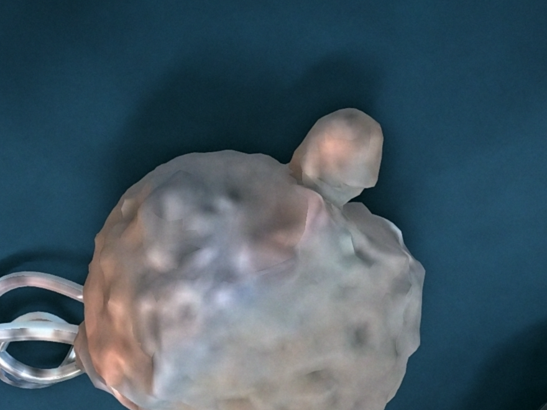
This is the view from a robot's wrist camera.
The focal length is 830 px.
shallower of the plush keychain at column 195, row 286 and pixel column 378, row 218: The plush keychain at column 195, row 286
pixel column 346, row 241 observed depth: 0.147m
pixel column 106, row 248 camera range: 0.147m
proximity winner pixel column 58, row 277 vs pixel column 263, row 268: Pixel column 263, row 268
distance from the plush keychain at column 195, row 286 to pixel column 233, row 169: 0.024m
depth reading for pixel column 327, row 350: 0.143m
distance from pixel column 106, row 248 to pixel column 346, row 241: 0.042m
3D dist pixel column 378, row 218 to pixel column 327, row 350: 0.034m
